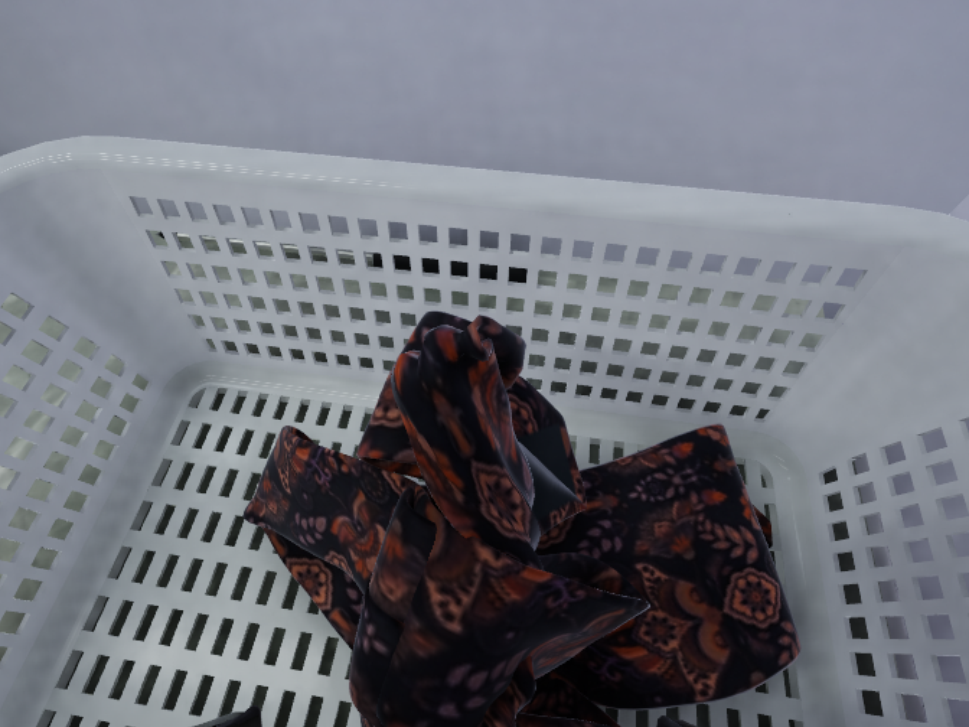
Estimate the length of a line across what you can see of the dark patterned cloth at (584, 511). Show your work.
Real size ≈ 15.0 cm
Edge pixels: (340, 635), (728, 439)
Size in pixels = √((728 - 340)² + (635 - 439)²) = 435 px
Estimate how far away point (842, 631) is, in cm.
18.3
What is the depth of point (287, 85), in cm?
22.1
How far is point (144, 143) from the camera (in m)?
0.185
